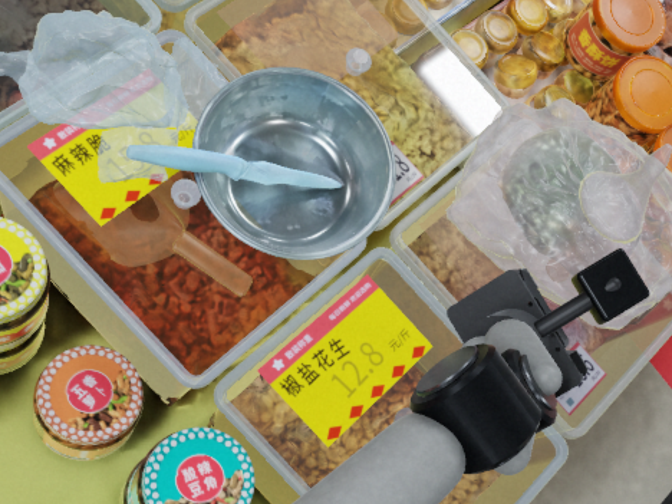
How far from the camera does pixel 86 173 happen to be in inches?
38.47

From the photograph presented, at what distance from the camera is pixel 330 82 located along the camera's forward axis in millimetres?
1002

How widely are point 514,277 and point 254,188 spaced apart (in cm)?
34.9

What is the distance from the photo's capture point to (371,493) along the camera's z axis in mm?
558

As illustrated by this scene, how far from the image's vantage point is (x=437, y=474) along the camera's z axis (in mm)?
569

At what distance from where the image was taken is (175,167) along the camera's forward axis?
923 mm

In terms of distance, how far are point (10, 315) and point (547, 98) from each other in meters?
0.69

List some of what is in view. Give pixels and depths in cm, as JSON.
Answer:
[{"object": "crumpled plastic bag", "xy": [82, 62], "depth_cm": 96.1}]

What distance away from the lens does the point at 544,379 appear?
2.095 feet

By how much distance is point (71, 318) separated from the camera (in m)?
1.12

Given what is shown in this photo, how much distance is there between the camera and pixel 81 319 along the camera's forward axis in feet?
3.68

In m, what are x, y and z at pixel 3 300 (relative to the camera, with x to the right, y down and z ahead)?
(-0.284, 0.044, 0.905)

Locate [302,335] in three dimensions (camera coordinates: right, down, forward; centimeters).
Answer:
(-3.2, 8.2, 97.9)
